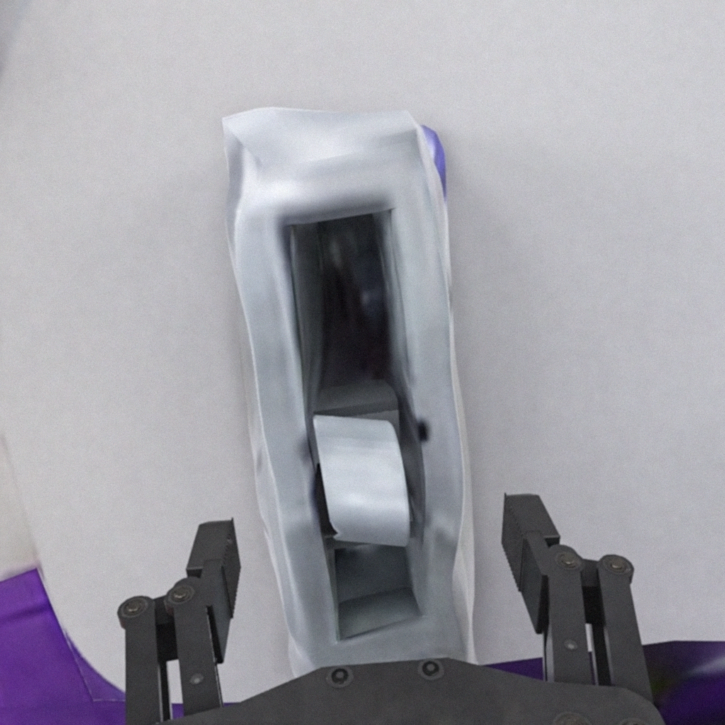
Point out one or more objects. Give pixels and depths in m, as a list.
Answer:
- white tape roll (362, 481): 0.177 m

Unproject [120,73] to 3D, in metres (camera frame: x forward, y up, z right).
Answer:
(0.245, 0.107, -0.090)

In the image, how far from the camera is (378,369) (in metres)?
0.240

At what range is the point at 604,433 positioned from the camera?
268 millimetres

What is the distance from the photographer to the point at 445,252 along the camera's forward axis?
0.629 feet

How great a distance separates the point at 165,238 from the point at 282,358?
0.103 meters

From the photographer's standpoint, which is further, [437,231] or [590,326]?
[590,326]

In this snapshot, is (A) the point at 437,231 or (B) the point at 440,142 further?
(B) the point at 440,142

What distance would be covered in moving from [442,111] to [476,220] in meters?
0.043

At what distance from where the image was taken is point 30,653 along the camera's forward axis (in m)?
0.273

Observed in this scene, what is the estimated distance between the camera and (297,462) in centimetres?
18.7

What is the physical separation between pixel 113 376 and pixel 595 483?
0.653ft

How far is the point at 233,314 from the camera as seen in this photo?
0.845 feet

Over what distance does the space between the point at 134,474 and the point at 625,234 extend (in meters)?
0.217

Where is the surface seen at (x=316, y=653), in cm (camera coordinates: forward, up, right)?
(21.7, -9.6, -1.5)

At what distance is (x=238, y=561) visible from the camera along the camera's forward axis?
0.172 meters

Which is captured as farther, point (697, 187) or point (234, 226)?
point (697, 187)

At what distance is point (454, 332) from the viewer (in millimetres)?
261
